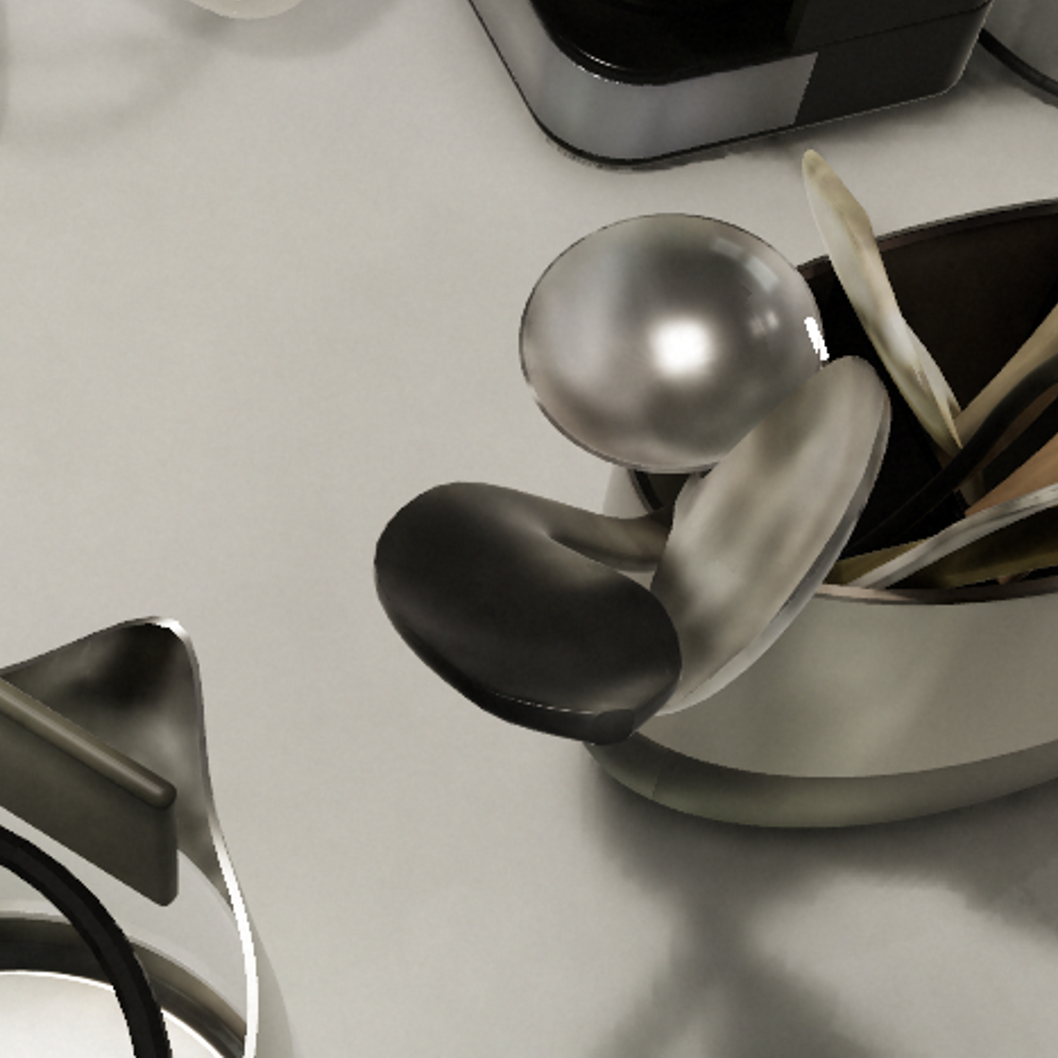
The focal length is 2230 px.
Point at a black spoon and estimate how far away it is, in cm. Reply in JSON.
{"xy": [465, 606], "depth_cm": 34.7}
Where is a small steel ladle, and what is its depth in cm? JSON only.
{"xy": [689, 309], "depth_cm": 48.8}
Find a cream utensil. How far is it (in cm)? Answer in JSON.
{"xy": [886, 327], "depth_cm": 49.8}
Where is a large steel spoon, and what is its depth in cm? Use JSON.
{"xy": [760, 558], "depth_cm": 40.6}
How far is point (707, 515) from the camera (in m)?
0.438
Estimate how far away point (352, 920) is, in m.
0.597
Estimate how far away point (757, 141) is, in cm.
75.8
